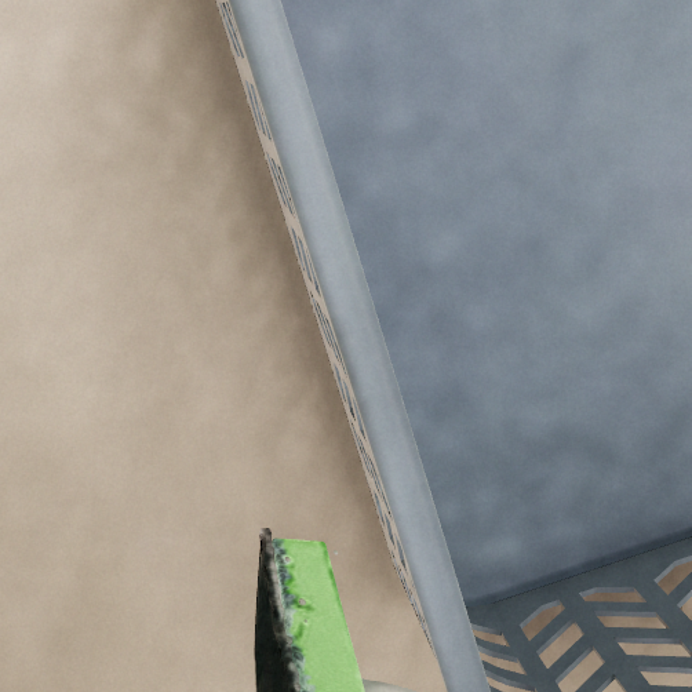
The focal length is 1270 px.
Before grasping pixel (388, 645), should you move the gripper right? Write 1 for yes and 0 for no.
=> 1
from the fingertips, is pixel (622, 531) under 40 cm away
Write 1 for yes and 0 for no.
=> 1
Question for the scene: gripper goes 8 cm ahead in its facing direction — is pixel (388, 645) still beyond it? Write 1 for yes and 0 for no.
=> 1
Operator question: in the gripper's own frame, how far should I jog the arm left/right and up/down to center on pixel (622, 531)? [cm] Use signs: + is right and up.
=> (13.8, -8.3)
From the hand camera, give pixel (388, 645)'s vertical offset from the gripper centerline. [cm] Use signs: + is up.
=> -11.4
